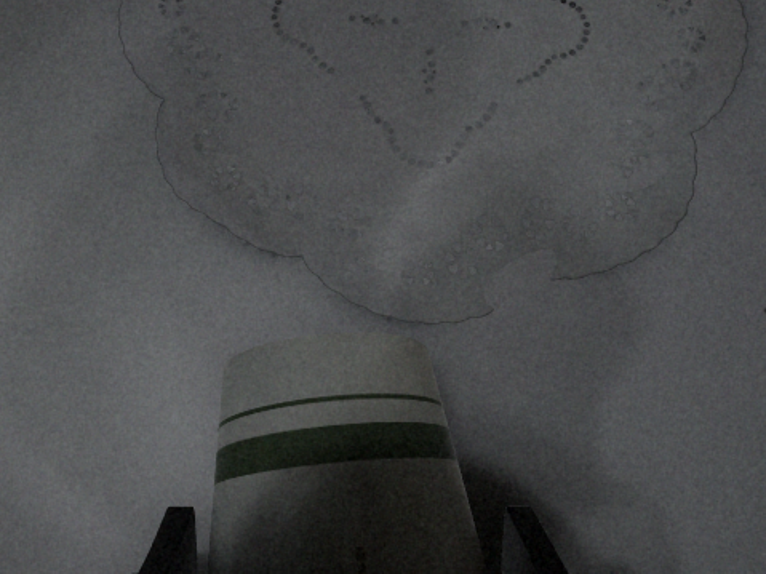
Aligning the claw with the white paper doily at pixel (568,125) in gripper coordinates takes 87 millimeters to the right and 115 millimeters up.
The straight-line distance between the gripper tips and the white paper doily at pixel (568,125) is 166 millimeters.
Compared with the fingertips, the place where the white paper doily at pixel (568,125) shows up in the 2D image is higher.
